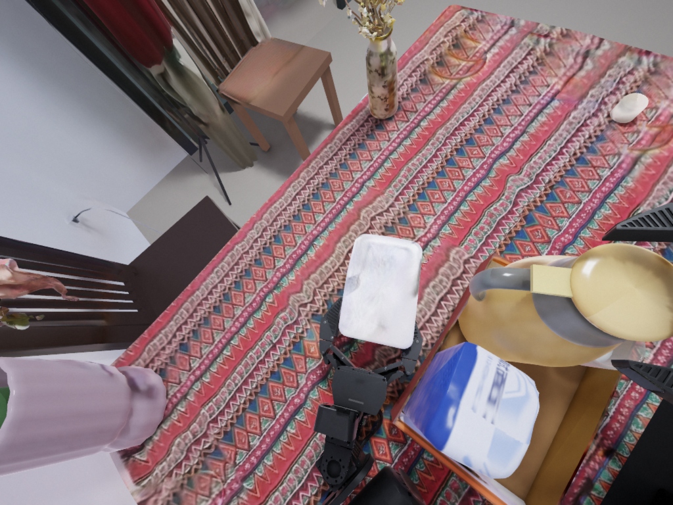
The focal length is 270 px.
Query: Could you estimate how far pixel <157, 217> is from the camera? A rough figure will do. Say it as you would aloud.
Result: One hundred seventy centimetres
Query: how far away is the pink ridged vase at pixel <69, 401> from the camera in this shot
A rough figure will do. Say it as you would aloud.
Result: Thirty-eight centimetres
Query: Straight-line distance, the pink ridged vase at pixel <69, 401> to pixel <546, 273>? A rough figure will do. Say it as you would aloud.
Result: Sixty-one centimetres
